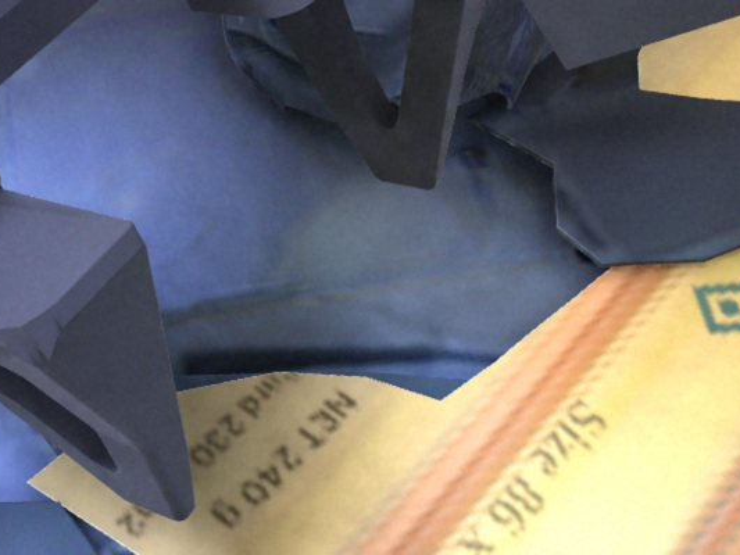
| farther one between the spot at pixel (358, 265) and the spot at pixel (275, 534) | the spot at pixel (358, 265) |
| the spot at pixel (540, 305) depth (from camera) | 30.9 cm |
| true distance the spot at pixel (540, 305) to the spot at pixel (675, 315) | 3.1 cm |
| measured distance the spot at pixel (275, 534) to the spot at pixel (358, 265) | 7.8 cm |
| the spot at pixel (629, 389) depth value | 28.7 cm |
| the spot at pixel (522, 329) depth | 30.4 cm |
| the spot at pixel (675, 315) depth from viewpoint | 30.0 cm |
